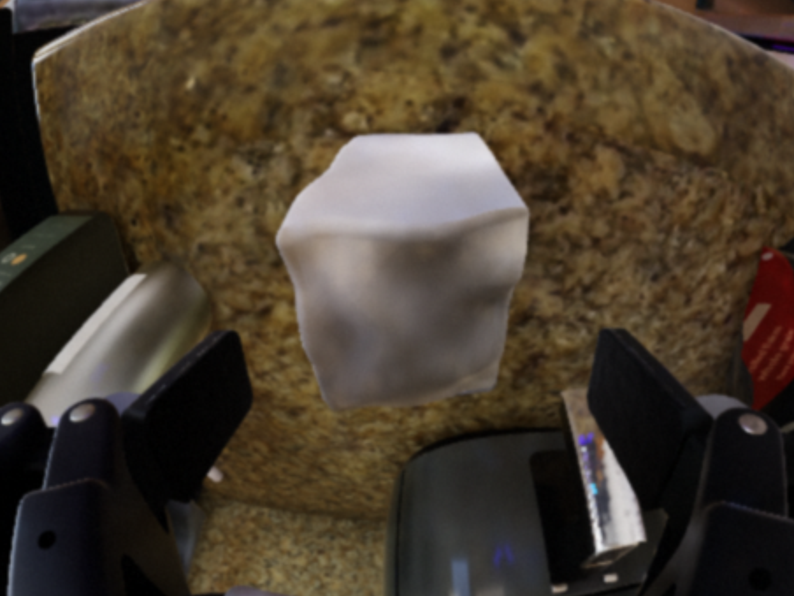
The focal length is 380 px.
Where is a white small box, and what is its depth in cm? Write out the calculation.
Position in the image: (394, 282)
Edges: (289, 276), (523, 263)
Span in pixels = √((523 − 289)² + (276 − 263)²) = 234 px
Real span ≈ 6.9 cm
Depth = focal length × real span / span in pixels = 380 × 6.9 / 234 = 11.2 cm
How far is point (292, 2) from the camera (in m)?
0.15
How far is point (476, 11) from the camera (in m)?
0.16
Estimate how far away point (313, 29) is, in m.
0.16
